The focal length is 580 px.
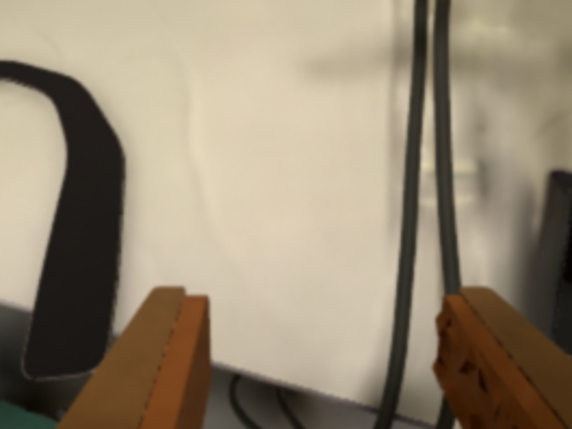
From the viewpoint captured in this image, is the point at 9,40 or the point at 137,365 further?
the point at 9,40

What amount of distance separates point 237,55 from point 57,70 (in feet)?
0.22

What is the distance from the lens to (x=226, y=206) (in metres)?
0.20

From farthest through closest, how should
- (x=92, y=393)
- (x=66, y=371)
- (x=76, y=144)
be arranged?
(x=76, y=144) → (x=66, y=371) → (x=92, y=393)

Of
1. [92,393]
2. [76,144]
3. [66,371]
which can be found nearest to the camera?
[92,393]

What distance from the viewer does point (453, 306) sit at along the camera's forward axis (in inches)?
2.82

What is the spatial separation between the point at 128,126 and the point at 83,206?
34mm

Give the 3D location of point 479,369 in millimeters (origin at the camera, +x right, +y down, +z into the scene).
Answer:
(20, 16, 61)

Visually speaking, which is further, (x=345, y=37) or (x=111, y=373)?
(x=345, y=37)

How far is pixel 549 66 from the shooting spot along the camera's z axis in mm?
215

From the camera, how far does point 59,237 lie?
0.19m

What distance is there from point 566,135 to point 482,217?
0.04 meters

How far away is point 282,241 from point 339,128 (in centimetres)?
4.6

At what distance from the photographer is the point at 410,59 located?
21.6 cm

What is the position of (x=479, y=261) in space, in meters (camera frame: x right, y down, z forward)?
(0.064, 0.015, 0.196)

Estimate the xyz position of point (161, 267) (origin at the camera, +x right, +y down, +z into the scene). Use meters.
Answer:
(-0.042, 0.018, 0.194)

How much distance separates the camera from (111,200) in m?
0.20

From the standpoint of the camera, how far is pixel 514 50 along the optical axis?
0.22 meters

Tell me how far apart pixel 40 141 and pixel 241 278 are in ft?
0.29

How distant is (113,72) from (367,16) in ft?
0.32

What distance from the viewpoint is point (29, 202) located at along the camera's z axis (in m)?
0.20

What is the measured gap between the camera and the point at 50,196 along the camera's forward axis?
201 millimetres

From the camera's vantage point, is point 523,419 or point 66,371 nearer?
point 523,419
